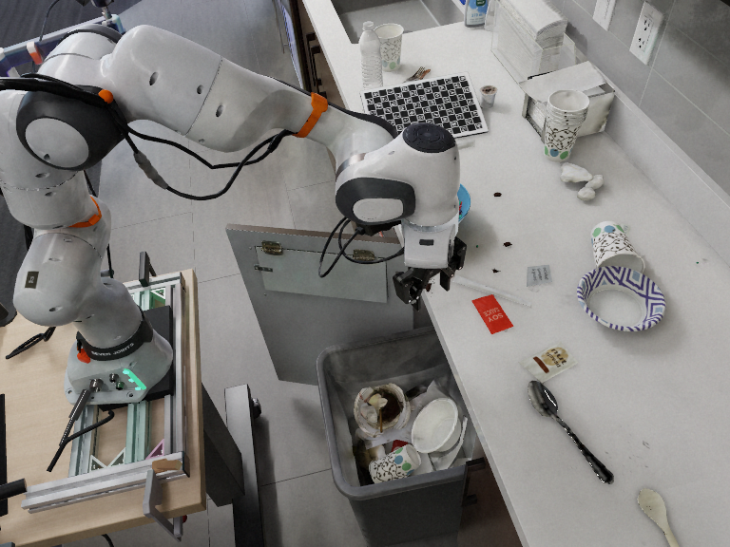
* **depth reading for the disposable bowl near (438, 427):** 151.8cm
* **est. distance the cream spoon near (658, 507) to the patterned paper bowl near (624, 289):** 41.7cm
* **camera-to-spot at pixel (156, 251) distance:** 251.1cm
